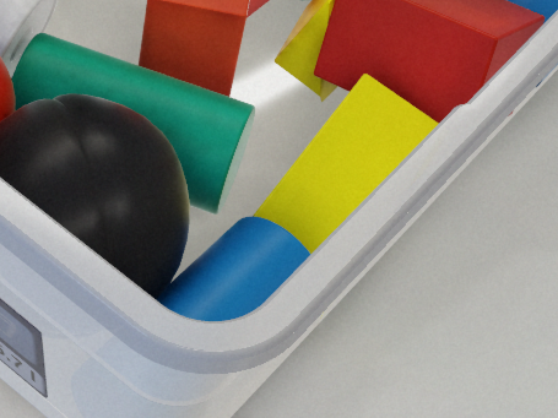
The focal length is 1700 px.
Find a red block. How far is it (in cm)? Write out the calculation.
Pixel: (200, 6)
Edges: (147, 1), (245, 21)
Size in pixels = √((245 - 147)² + (21 - 1)²) = 100 px
True size ≈ 2.6 cm
Depth = focal length × true size / size in pixels = 1700 × 2.6 / 100 = 44.2 cm
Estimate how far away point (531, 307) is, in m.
0.45
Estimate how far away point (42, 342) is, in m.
0.36
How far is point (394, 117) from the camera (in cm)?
43.5
